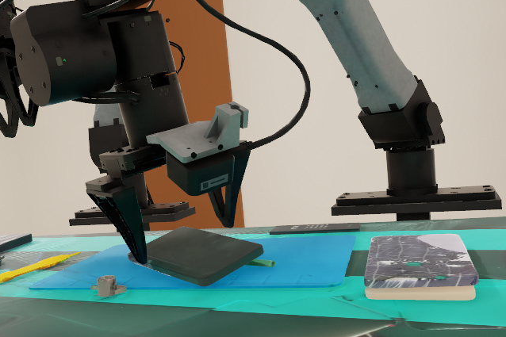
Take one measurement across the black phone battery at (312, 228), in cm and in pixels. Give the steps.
Real size ≈ 10.5 cm
Edges: (271, 230), (360, 227)
Size in pixels = √((360 - 271)² + (230 - 227)²) = 89 px
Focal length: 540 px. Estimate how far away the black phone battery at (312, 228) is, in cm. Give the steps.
Depth = focal length × real size / size in pixels = 540 × 10.5 / 89 = 63.7 cm
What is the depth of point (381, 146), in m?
0.747
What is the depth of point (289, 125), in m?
0.459
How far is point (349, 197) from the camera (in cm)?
76.5
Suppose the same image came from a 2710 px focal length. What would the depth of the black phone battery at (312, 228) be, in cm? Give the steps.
Depth = focal length × real size / size in pixels = 2710 × 10.5 / 89 = 319.7 cm
